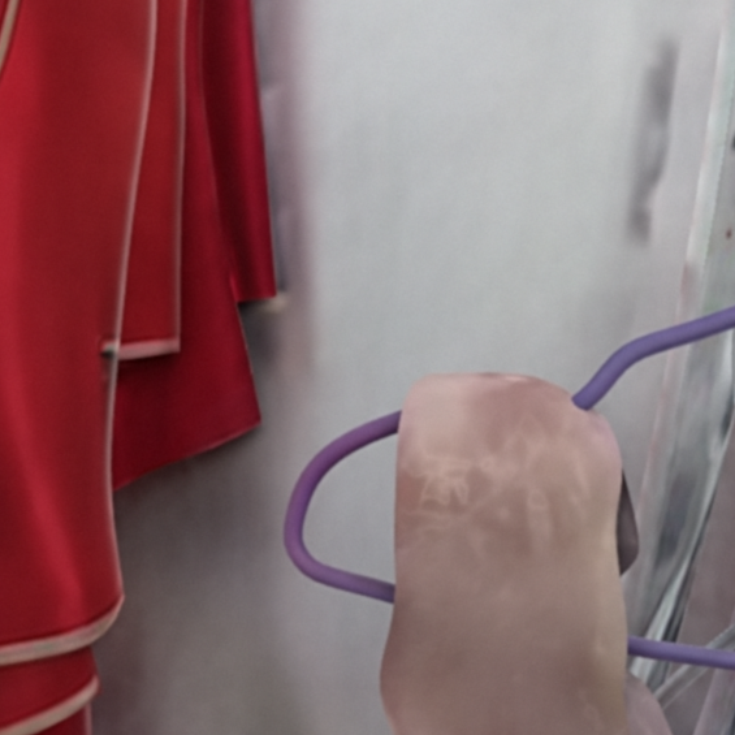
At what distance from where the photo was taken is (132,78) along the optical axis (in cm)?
31.9

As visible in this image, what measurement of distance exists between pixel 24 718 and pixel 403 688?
0.194 metres

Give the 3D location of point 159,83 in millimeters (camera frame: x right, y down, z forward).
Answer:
(-116, -149, 392)

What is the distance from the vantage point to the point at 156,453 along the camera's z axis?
47.3 centimetres

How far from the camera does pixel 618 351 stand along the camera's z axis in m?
0.180

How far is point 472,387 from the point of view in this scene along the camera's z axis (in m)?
0.188

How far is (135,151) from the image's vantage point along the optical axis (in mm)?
337

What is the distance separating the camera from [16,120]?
0.888 feet

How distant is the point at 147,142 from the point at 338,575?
0.279m

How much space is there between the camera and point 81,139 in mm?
302

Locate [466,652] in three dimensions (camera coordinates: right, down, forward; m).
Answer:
(0.023, 0.071, 0.185)

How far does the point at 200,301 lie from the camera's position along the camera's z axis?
458mm

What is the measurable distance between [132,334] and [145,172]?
8.6 centimetres

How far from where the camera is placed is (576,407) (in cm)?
18.4

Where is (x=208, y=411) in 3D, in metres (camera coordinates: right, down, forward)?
(-0.099, 0.027, 0.477)
